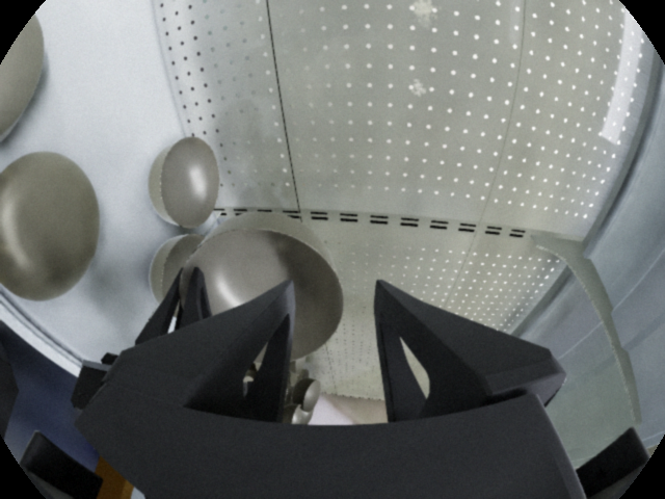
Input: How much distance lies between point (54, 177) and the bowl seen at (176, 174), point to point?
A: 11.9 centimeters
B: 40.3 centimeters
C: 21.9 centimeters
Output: C
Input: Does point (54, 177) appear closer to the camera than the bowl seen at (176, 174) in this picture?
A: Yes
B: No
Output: A
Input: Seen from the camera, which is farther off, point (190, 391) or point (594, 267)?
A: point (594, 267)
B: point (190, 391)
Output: A
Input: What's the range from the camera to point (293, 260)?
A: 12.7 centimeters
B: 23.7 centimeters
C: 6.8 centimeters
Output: B
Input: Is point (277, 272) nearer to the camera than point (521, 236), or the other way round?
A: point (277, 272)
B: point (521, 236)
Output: A
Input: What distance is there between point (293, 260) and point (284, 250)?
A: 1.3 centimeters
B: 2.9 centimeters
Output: A
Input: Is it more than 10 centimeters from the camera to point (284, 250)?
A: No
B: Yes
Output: B
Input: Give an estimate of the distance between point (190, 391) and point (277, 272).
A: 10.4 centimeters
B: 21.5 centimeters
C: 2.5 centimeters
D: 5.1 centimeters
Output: B
